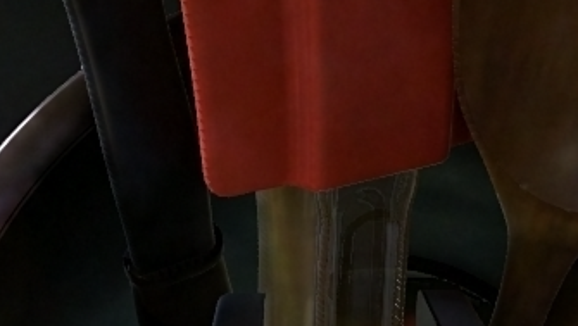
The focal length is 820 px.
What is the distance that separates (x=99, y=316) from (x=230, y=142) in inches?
2.91

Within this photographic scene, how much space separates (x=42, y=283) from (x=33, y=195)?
0.02 metres

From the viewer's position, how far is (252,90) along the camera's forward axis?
4.49 inches

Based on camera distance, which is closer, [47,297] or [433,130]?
[433,130]

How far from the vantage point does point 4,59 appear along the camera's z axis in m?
0.32

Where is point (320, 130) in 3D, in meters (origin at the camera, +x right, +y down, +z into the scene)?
(0.004, -0.005, 0.117)

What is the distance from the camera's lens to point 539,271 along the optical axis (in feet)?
0.43

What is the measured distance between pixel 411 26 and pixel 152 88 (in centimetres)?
4.0

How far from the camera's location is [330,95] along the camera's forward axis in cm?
11.4

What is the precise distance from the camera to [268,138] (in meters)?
0.12

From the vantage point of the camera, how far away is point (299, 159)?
122 mm

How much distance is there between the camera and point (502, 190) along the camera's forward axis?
0.417 feet

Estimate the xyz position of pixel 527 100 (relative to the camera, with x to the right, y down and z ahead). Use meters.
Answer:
(0.035, -0.009, 0.122)

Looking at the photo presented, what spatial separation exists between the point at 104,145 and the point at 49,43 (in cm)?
21.0

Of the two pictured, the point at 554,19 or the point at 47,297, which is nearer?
the point at 554,19

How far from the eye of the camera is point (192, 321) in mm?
157

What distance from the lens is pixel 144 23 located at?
12.2 centimetres

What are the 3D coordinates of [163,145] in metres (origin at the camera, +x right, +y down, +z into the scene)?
(-0.019, -0.003, 0.127)

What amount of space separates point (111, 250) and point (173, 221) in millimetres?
35
